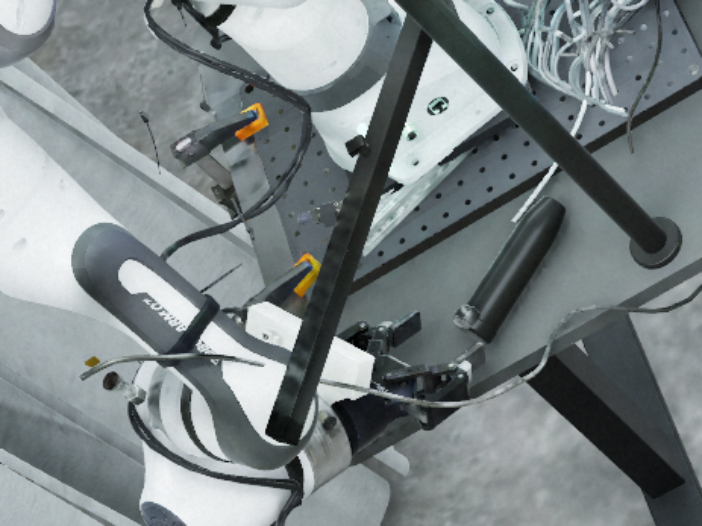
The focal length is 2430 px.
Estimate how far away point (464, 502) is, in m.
3.318
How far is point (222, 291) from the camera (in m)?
3.105
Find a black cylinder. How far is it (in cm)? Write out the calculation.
Pixel: (523, 264)
Edge pixels: (468, 334), (557, 201)
Span in pixels = √((557 − 468)² + (334 − 201)²) = 160 px
Real span ≈ 15.2 cm
Depth = focal length × real span ÷ span in pixels = 2430 × 15.2 ÷ 160 = 230.8 cm
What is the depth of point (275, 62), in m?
2.248
